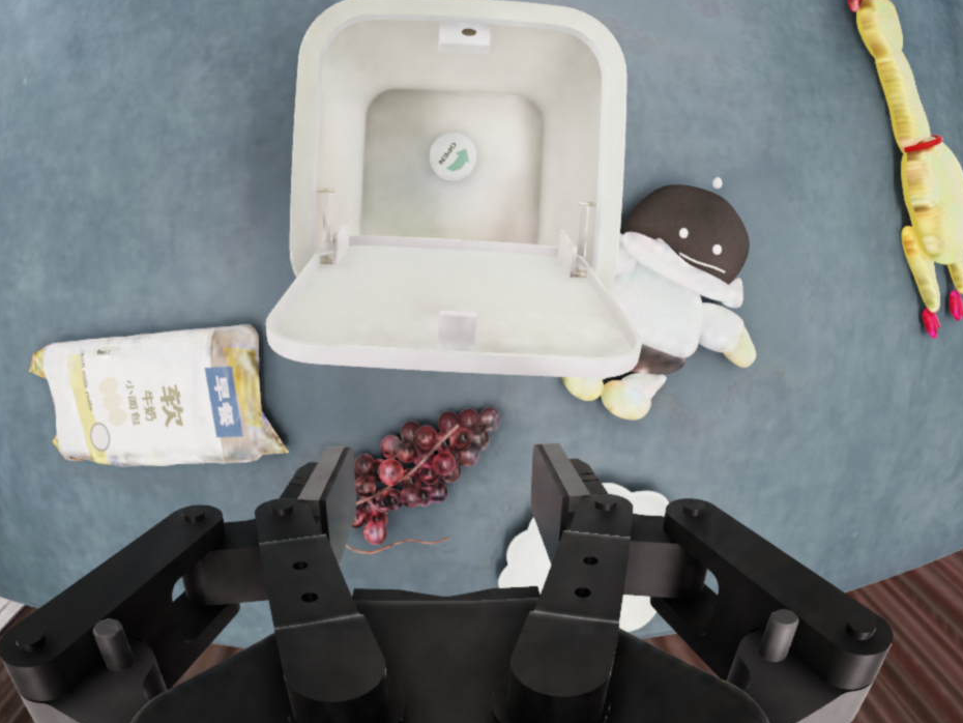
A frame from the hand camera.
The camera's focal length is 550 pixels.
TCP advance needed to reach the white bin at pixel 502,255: 0.110 m.
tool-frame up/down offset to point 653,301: Up 0.029 m.
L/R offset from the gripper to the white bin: Right 0.028 m.
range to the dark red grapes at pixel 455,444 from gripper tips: 0.249 m.
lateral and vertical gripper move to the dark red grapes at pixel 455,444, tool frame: Right 0.011 m / down 0.080 m.
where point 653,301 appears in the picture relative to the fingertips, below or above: Above.
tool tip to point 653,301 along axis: 0.199 m.
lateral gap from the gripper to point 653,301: Right 0.141 m.
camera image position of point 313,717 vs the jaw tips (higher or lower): Lower.
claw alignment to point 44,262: Left 0.340 m / up 0.060 m.
